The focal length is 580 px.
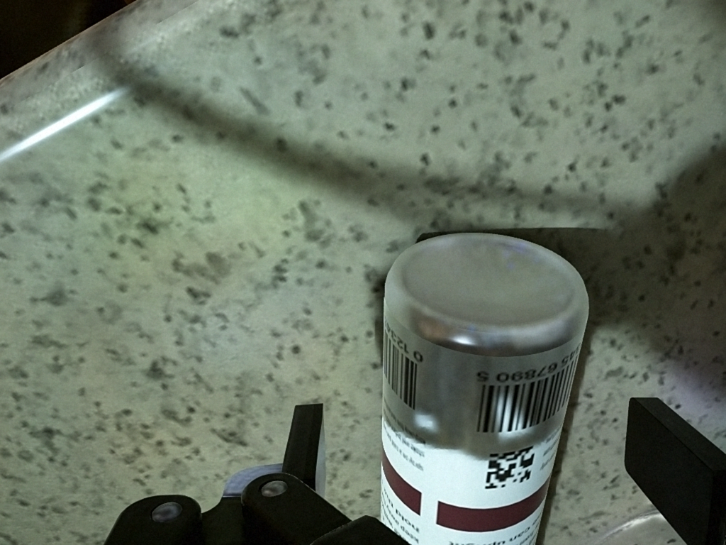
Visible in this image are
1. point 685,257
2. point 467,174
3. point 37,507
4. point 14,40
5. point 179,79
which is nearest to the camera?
point 179,79

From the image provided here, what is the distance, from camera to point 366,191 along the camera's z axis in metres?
0.165

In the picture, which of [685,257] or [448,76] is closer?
[448,76]

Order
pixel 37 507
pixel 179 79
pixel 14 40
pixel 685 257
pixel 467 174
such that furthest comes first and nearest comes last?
pixel 14 40
pixel 37 507
pixel 685 257
pixel 467 174
pixel 179 79

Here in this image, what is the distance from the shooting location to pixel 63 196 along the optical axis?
0.158 meters

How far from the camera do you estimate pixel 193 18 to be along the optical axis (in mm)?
141

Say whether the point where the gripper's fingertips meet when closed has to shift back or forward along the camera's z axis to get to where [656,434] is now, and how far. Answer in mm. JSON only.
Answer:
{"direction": "back", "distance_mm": 26}

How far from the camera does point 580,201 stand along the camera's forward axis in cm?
17.3

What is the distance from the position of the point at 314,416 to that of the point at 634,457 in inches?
3.31

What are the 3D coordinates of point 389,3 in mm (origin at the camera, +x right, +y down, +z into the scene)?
(6, -65, 141)

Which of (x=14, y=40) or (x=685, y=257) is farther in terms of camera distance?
(x=14, y=40)

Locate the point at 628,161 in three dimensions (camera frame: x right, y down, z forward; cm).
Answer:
(7.7, -3.2, 16.8)

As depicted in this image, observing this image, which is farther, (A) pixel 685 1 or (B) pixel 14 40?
(B) pixel 14 40

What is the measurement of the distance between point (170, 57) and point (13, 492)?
0.170 metres

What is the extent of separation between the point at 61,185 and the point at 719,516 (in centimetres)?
17.5

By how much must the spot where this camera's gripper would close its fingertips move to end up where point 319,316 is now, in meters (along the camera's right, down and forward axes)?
(-0.044, -0.026, 0.019)

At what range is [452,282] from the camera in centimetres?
16.2

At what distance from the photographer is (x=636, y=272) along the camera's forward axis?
0.188 m

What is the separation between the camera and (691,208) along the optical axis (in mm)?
178

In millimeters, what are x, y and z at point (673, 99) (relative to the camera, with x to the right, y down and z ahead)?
(85, -47, 160)

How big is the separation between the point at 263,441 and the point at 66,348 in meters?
0.074

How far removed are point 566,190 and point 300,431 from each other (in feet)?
0.335

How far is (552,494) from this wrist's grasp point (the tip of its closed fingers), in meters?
0.104

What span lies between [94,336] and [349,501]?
0.118 m

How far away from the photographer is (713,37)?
5.99 inches

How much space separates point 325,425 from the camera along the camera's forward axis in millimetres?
210

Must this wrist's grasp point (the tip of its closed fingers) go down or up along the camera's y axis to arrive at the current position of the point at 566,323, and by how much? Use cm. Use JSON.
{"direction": "up", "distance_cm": 2.8}
